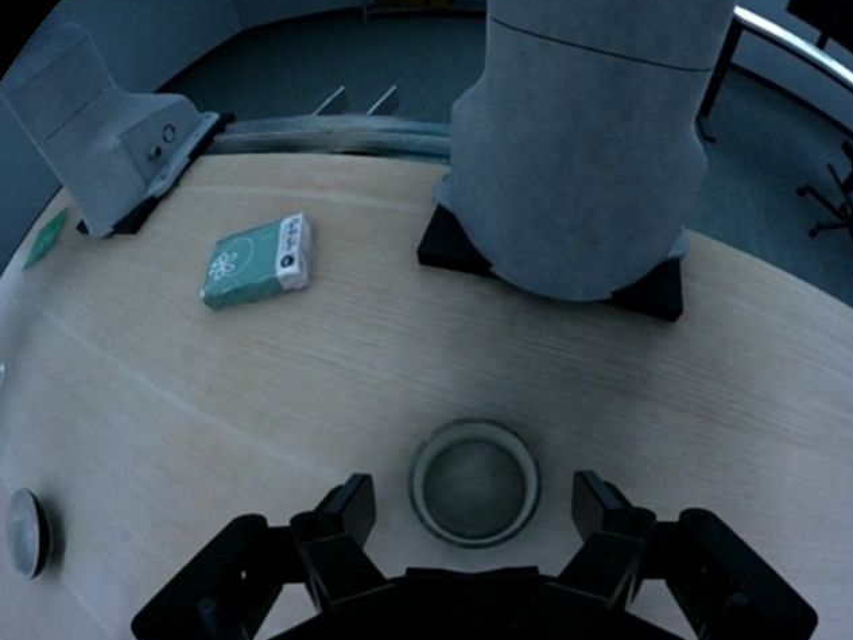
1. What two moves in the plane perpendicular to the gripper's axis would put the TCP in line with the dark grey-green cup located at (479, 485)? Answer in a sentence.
In the end effector's frame, pointing the fingers straight at the dark grey-green cup located at (479, 485) calls for a shift of 0.3 cm to the right and 1.2 cm down.
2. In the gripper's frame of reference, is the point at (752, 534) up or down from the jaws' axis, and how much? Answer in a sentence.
The up/down offset of the point at (752, 534) from the tool axis, in the tool frame, is 5.0 cm down.
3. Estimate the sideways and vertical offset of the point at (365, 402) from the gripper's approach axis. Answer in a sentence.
The sideways and vertical offset from the gripper's axis to the point at (365, 402) is 5.9 cm to the left and 2.5 cm up.
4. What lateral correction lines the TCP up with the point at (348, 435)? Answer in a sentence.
Seen from the wrist camera, the point at (348, 435) is offset from the fingertips by 6.7 cm to the left.
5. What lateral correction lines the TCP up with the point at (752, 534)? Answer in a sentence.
Seen from the wrist camera, the point at (752, 534) is offset from the fingertips by 16.5 cm to the right.
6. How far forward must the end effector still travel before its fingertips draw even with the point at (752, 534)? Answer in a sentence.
The approach depth from the fingertips to the point at (752, 534) is about 1.6 cm.
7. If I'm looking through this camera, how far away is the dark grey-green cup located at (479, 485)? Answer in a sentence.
Relative to the camera, the dark grey-green cup located at (479, 485) sits at a depth of 18.2 cm.
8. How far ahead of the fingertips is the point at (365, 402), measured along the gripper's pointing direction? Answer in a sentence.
The gripper's remaining advance to be level with the point at (365, 402) is 6.0 cm.
